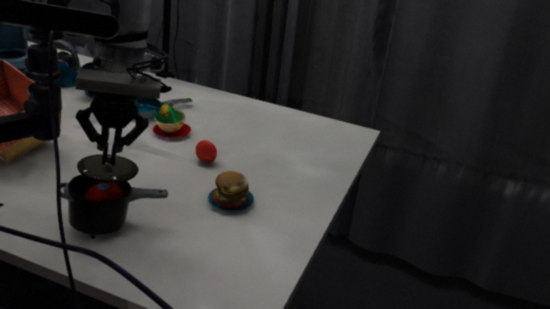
1. Camera-to-round pot lid at pixel column 121, row 169 range?
[1] 400.5 centimetres
[2] 200.6 centimetres
[3] 100.5 centimetres
[4] 799.8 centimetres
3
2. Could you estimate how far the toy hamburger at pixel column 235, row 185 is from the camera?
[1] 111.4 centimetres
[2] 208.3 centimetres
[3] 389.5 centimetres
[4] 59.6 centimetres
1
3. Say the depth of the red fruit at pixel column 209, row 149.
[1] 58.6 centimetres
[2] 26.9 centimetres
[3] 127.5 centimetres
3
4. I'm trying to figure out how much farther back the point at column 164, row 209 is than the point at column 108, row 278. Any idea?
[1] 11.1 centimetres
[2] 34.0 centimetres
[3] 19.5 centimetres
[4] 6.4 centimetres
3
5. Is the toy corn at pixel column 168, row 117 in excess of 90 centimetres from the lens?
[1] Yes
[2] No
1
